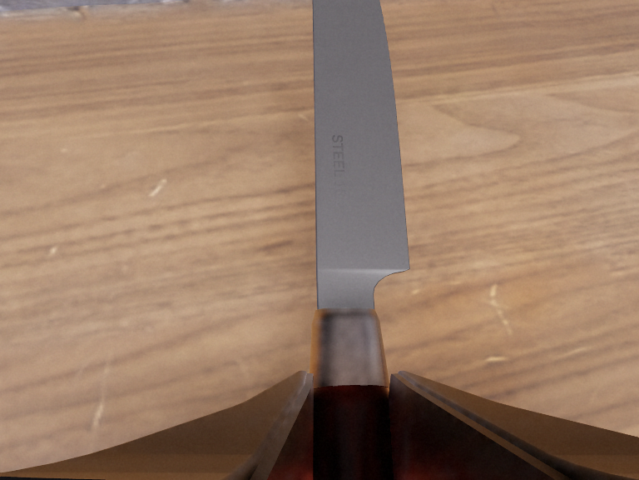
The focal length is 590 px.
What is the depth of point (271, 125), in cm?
24.2
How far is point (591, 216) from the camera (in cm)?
24.1
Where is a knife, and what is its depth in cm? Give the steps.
Location: (365, 152)
Opposite edges: (315, 239), (407, 240)
Span in the image = sqrt((407 - 315)**2 + (240 - 239)**2) = 92 px
True span ~ 1.8 cm
Depth = focal length * true span / span in the image = 590 * 1.8 / 92 = 11.5 cm
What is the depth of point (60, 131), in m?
0.23
